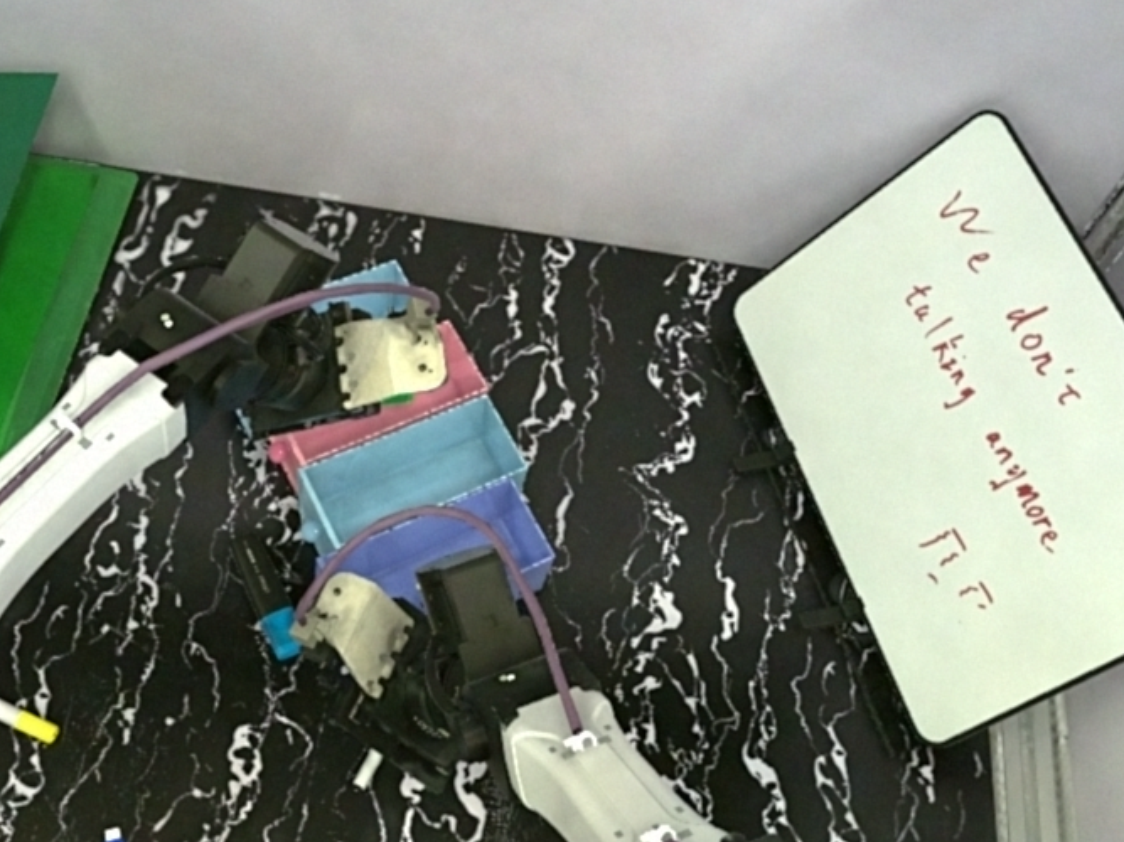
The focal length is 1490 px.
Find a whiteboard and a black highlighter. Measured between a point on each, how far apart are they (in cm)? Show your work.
Whiteboard: at (893, 406), depth ≈ 120.7 cm
Black highlighter: at (246, 546), depth ≈ 119.9 cm
Gap across the image ≈ 53.5 cm
Depth gap = 120.7 - 119.9 = 0.8 cm
Distance = √(gap across the image² + depth gap²) = √(53.5² + 0.8²) = 53.5 cm
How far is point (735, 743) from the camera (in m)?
1.150
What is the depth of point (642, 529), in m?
1.246
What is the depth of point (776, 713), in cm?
116.5
